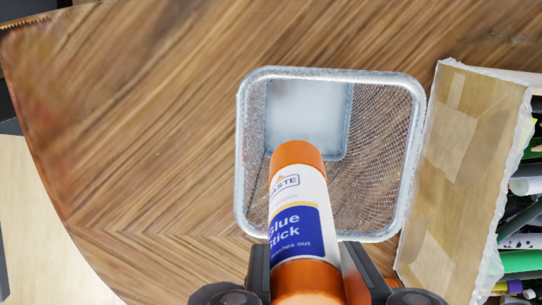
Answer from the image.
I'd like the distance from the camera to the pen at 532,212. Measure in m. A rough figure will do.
0.28 meters.

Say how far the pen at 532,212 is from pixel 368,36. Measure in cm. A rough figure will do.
18 centimeters.

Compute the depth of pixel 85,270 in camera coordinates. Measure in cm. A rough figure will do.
157 centimeters.

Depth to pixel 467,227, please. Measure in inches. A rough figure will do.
10 inches.

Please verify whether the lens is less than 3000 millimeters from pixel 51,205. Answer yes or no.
Yes.

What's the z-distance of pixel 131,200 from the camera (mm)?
332 millimeters.

